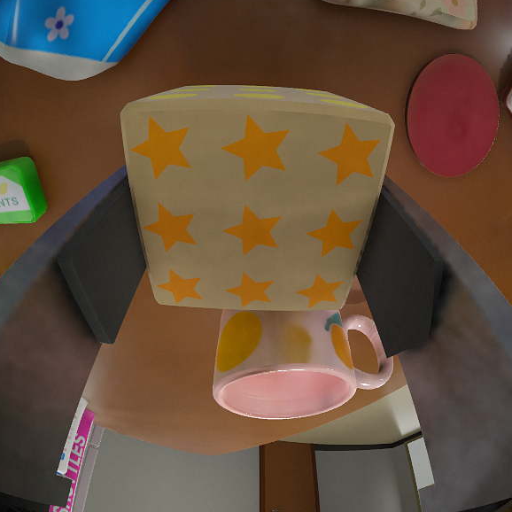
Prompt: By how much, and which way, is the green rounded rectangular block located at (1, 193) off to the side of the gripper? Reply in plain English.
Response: Close to 205 millimetres left.

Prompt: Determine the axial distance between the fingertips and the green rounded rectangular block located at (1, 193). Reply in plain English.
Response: About 79 millimetres, forward only.

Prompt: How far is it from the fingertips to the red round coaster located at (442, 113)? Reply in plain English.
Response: approx 162 millimetres

